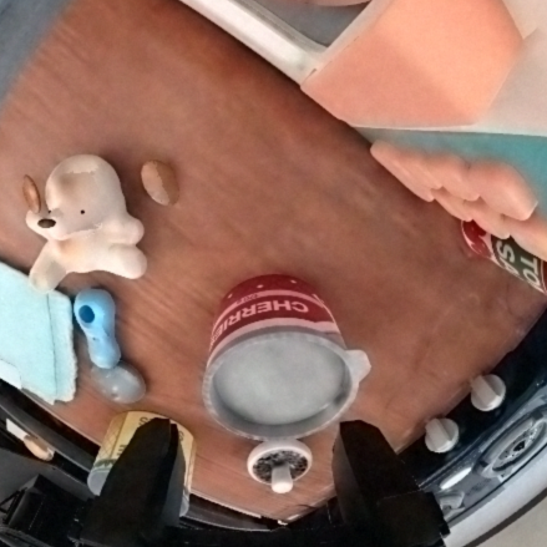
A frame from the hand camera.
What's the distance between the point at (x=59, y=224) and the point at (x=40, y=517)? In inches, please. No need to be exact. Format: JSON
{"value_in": 13}
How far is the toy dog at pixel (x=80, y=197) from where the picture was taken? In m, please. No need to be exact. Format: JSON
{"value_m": 0.12}
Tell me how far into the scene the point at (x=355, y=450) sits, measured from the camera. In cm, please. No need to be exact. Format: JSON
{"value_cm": 9}
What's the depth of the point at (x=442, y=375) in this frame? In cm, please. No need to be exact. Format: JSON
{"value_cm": 22}
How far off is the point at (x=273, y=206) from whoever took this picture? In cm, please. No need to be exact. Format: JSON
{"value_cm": 16}
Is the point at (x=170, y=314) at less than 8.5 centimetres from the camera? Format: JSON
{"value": false}
